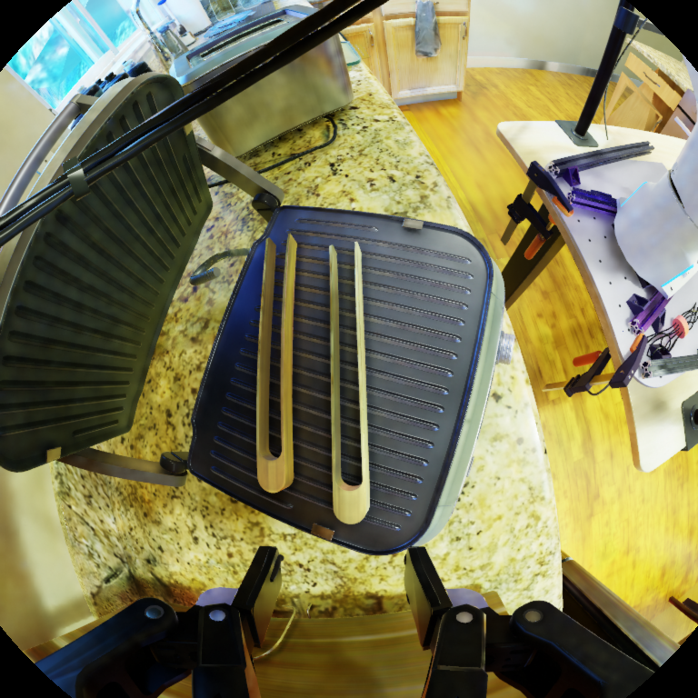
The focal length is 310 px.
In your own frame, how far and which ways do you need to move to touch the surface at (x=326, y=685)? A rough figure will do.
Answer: 2 cm to the left, 19 cm down, 5 cm forward
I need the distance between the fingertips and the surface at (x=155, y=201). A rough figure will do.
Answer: 28 cm
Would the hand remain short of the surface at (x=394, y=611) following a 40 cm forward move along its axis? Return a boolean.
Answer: false
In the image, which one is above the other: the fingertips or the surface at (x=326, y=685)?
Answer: the fingertips
